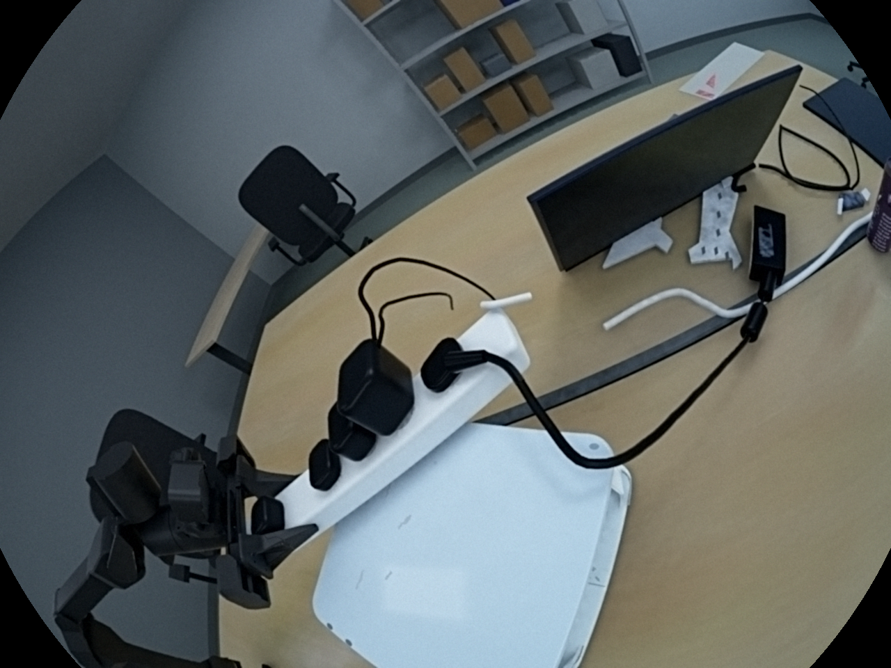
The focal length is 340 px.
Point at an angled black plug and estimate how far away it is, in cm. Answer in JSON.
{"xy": [434, 372], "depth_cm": 25.7}
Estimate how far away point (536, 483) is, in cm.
21.8
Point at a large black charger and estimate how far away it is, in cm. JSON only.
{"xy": [367, 399], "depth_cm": 23.2}
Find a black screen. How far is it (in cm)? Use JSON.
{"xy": [700, 140], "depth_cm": 24.9}
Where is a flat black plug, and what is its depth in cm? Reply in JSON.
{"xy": [324, 458], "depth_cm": 26.5}
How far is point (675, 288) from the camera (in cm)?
37.2
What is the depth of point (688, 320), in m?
0.343
